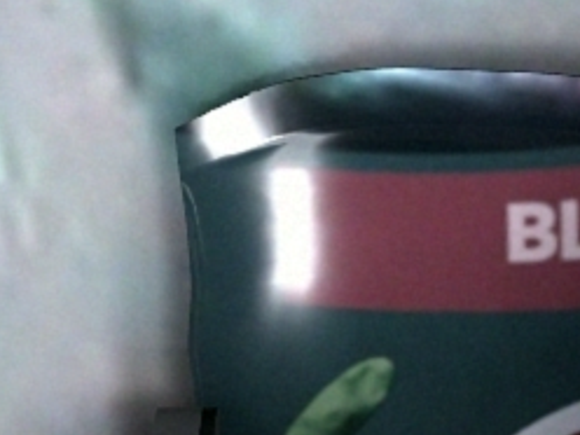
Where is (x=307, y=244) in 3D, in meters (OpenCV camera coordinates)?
(0.002, 0.003, 0.148)

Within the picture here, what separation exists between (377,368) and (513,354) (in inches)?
0.56

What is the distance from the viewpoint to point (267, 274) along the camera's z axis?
15.0 centimetres

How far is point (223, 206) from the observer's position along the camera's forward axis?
14.9 cm

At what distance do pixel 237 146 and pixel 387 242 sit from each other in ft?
0.060

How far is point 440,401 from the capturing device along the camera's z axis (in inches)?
6.01

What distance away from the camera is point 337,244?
14.8cm

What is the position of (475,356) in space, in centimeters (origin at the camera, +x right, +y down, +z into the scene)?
(2.0, 1.5, 15.1)

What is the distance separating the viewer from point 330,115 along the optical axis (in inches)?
5.73

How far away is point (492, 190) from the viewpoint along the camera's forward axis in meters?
0.145

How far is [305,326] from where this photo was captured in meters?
0.151

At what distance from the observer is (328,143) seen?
0.146 meters

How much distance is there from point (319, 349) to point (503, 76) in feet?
0.113

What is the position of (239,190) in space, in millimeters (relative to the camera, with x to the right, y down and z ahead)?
(-5, -3, 148)

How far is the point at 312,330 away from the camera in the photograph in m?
0.151
